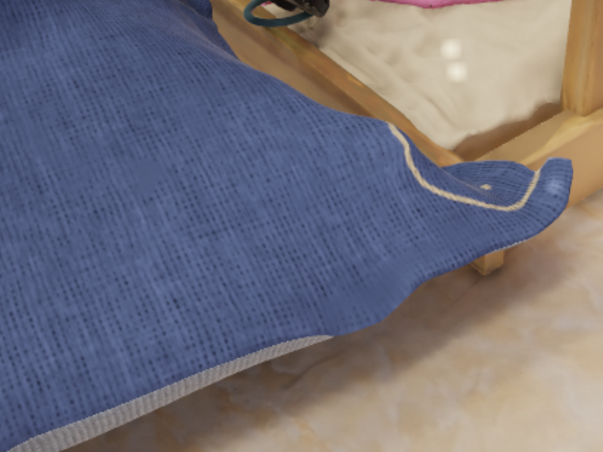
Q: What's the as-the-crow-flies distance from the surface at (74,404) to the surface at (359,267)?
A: 135 millimetres or so.
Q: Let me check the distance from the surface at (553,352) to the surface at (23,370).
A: Roughly 263 millimetres in a straight line.
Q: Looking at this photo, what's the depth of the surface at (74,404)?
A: Roughly 343 millimetres.
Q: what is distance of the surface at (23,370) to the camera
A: 344 millimetres.
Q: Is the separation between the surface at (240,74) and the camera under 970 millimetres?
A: Yes
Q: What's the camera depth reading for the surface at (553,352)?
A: It's 450 millimetres away.
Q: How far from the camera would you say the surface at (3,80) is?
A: Somewhere near 403 millimetres.
